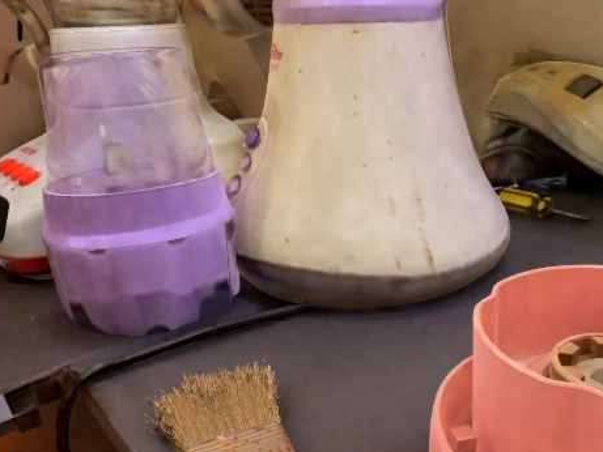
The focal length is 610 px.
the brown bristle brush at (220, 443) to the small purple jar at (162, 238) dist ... 13.0 centimeters
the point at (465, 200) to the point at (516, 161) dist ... 21.8 centimeters
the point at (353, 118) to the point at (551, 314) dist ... 18.4 centimeters
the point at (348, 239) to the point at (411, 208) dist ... 4.3 centimeters
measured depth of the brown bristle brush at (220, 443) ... 23.8 centimeters
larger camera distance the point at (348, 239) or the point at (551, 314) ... The point at (348, 239)
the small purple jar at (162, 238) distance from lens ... 33.3 centimeters
